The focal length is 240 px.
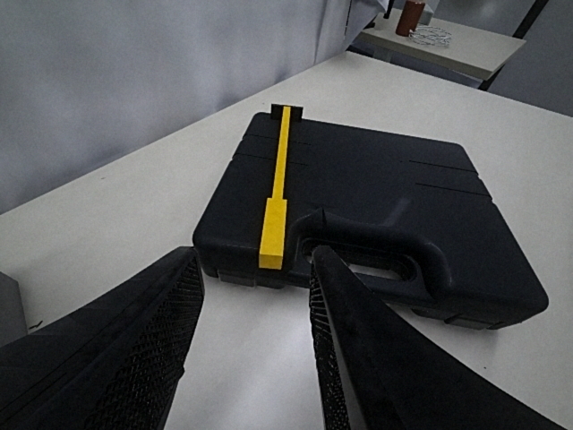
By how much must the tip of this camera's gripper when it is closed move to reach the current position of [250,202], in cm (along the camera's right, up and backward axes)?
(-2.0, 3.0, -12.0)

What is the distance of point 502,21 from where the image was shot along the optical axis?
1234mm

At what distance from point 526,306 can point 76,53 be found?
438mm

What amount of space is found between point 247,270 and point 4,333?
16.0cm

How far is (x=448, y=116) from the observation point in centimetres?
48.1

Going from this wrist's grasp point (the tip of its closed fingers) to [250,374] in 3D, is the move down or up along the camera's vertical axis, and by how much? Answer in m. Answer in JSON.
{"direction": "down", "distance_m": 0.096}

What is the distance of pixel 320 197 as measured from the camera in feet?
0.71

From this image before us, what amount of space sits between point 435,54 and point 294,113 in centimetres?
76.0

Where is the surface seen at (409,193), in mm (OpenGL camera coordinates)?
(116, 20, -230)

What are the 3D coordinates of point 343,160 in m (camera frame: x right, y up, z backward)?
(0.060, 0.057, -0.255)

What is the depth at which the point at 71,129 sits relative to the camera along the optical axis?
26.4 centimetres

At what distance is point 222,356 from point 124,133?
0.962ft

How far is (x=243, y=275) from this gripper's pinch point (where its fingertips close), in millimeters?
119

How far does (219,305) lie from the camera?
206 millimetres

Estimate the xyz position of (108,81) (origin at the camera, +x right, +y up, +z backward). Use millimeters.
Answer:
(-196, 147, -268)

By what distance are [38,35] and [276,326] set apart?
323 millimetres

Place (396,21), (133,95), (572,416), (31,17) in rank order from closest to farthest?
(572,416) → (31,17) → (133,95) → (396,21)

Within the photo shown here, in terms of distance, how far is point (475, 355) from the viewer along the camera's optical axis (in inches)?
7.77

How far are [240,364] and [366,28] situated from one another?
44.30 inches

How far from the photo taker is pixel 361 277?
0.19m

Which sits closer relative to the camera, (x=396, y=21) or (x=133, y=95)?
(x=133, y=95)

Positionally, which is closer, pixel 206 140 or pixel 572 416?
pixel 572 416

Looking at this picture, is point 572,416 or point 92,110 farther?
point 92,110

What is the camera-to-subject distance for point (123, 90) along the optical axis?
284 mm

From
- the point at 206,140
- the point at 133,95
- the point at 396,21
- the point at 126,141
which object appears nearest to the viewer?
the point at 133,95

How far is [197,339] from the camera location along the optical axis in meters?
0.19

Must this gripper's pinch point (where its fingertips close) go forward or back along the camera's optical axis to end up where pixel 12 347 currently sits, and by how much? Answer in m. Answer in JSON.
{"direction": "back", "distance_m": 0.046}
